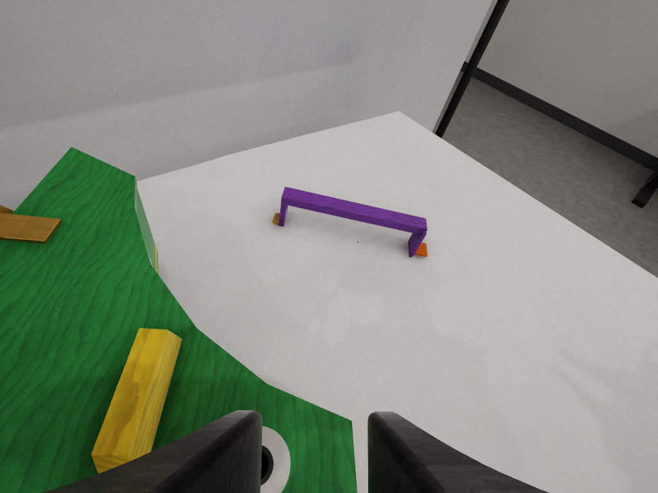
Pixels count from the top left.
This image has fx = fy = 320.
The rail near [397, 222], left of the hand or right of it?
right
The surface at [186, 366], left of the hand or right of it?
left
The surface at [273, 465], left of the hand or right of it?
left
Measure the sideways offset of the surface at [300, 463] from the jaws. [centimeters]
left by 0.8cm
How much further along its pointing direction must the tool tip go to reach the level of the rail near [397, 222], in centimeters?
~26.2cm
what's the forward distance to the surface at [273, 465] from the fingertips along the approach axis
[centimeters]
~4.7cm
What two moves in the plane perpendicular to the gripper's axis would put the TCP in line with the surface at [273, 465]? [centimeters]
left by 1.7cm and down by 2.8cm
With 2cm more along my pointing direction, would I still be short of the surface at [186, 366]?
yes
